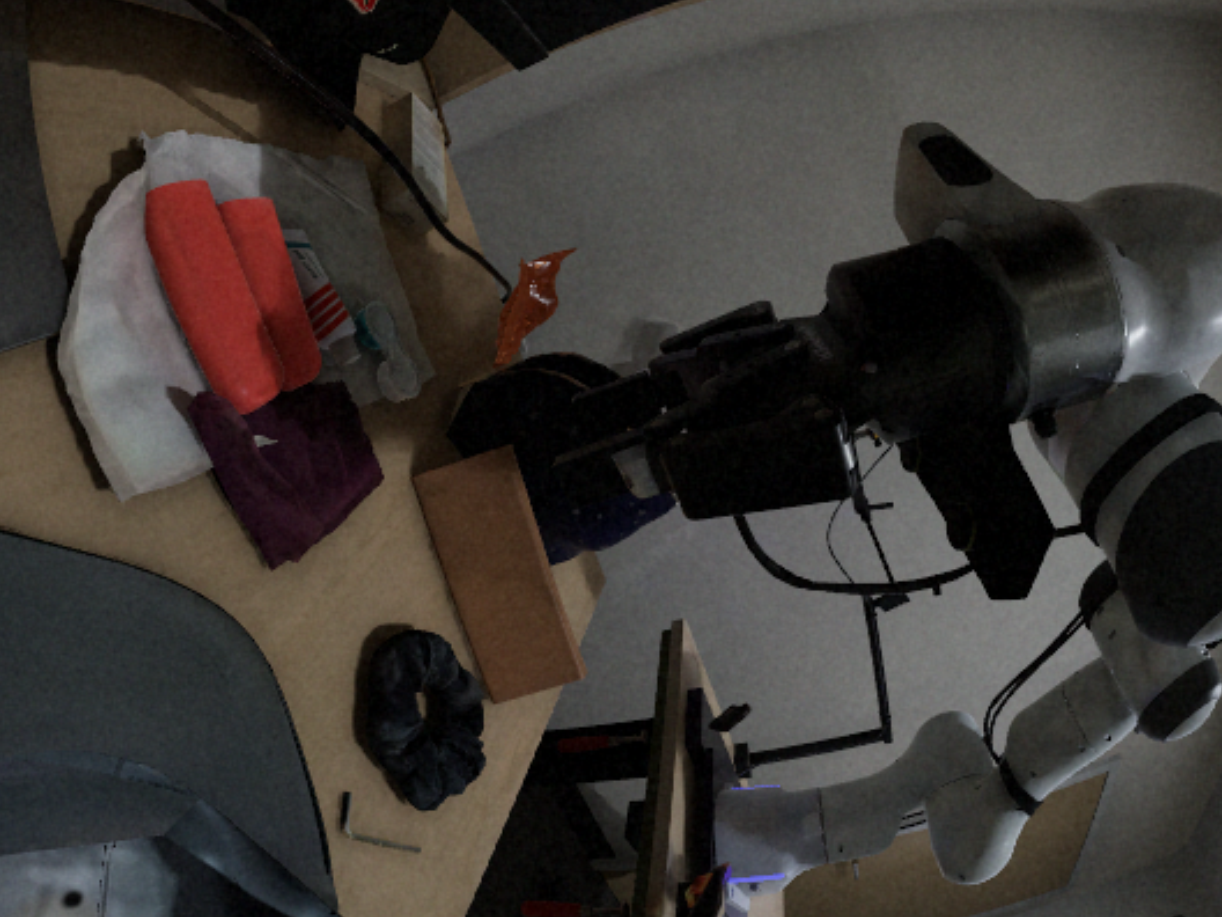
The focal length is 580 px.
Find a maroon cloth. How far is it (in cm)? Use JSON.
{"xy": [311, 487], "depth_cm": 26.1}
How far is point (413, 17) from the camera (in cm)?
31.3
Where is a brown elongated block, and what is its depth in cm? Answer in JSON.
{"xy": [482, 505], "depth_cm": 35.5}
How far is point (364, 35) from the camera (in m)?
0.300
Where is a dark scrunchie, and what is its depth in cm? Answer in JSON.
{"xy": [415, 649], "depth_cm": 28.2}
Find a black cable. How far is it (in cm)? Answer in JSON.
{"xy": [295, 72], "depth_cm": 18.1}
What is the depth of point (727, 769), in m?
0.897
